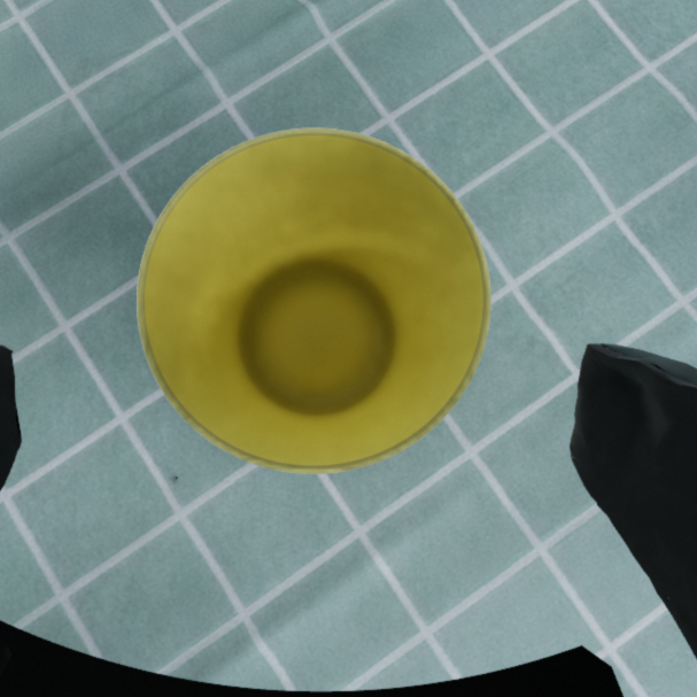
Query: camera distance: the yellow cup at column 343, row 361 less than the point at column 418, row 389?
Result: No
Query: distance camera the point at column 676, row 272
Measure in cm. Don't use digits.
Result: Twenty-one centimetres
Query: What's the camera's distance to the point at column 430, row 98? Measure in cm. Don't use digits.
Result: Twenty-two centimetres
Query: What's the camera depth reading for the point at column 442, row 625? Measure in cm. Don't use digits.
Result: Twenty centimetres
Query: What's the camera's distance to the point at column 512, row 85? Measure in cm. Don't use digits.
Result: Twenty-two centimetres
Query: Tell me if the point at column 369, row 248 is beyond 10 centimetres from the camera.
Result: Yes
Query: From the camera, how far is the point at column 124, row 71? Measure in cm. Don't use digits.
Result: Twenty-one centimetres
